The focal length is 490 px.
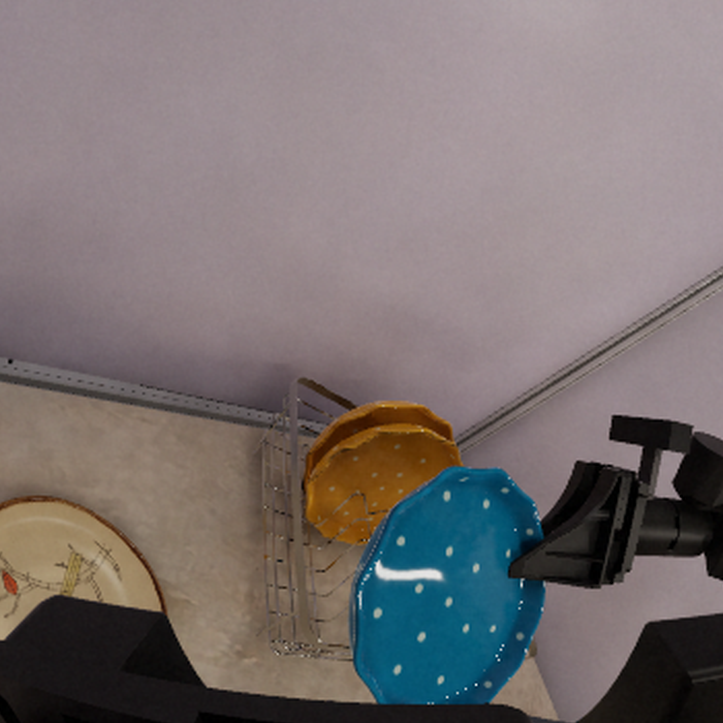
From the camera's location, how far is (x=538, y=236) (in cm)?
58.3

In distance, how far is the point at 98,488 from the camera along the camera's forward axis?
1.336 ft

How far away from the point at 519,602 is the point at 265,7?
1.662 ft

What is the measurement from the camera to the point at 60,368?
50.3cm

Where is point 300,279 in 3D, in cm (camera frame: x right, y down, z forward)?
(-6.8, -9.1, 53.7)

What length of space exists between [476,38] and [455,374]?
56.5 cm

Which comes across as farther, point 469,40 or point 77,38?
point 469,40

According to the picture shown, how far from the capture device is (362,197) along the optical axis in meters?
0.469

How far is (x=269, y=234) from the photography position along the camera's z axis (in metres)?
0.472

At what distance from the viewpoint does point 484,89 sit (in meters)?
0.395

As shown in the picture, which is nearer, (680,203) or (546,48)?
(546,48)

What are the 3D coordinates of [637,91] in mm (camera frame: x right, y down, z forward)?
(275, -308, 414)

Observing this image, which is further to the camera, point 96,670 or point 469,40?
point 469,40

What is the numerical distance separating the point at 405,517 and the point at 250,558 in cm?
26.5

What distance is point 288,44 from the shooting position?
0.321 m

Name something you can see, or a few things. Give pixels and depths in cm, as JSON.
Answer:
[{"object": "metal wire dish rack", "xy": [294, 488], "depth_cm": 44.6}, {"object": "blue plate", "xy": [447, 639], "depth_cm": 30.3}]

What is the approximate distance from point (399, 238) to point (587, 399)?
23.38 inches

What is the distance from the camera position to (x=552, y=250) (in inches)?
24.17
